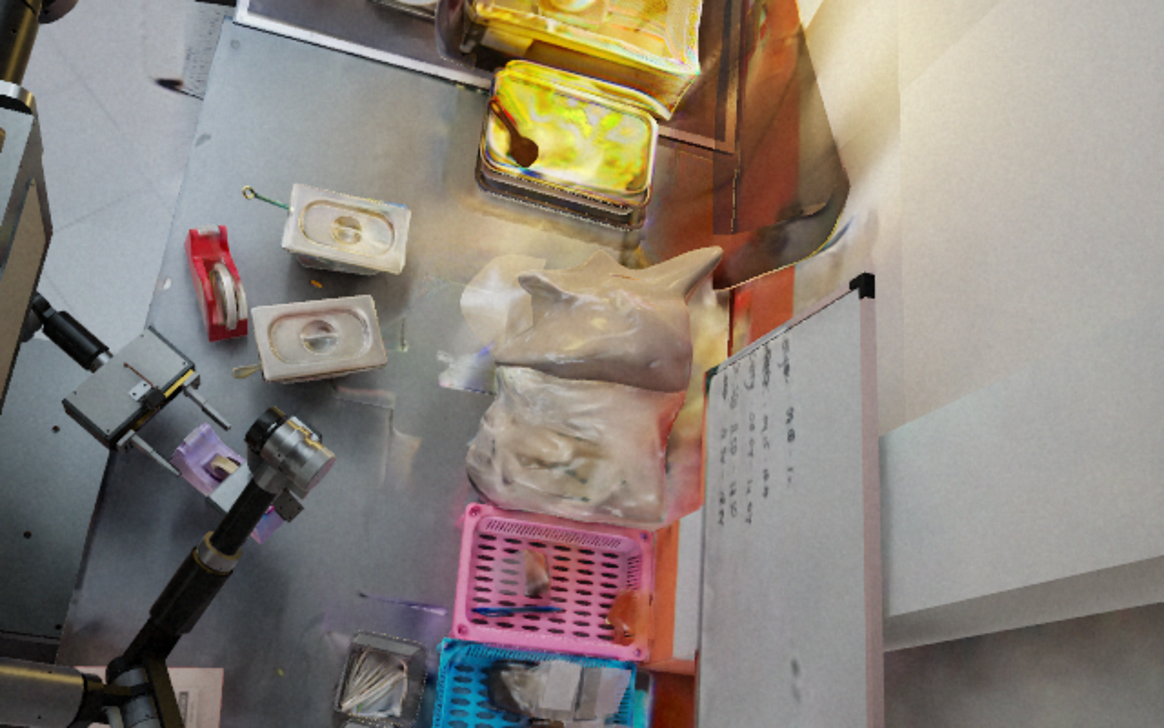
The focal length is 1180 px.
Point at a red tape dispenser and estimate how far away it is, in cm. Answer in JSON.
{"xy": [228, 317], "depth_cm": 169.8}
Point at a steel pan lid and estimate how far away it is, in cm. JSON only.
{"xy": [310, 333], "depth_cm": 170.9}
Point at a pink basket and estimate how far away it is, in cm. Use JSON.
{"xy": [621, 650], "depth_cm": 174.9}
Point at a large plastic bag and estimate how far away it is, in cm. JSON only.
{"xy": [608, 437], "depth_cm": 175.3}
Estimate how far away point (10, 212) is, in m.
1.165
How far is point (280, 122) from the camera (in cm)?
191.0
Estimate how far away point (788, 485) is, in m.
1.446
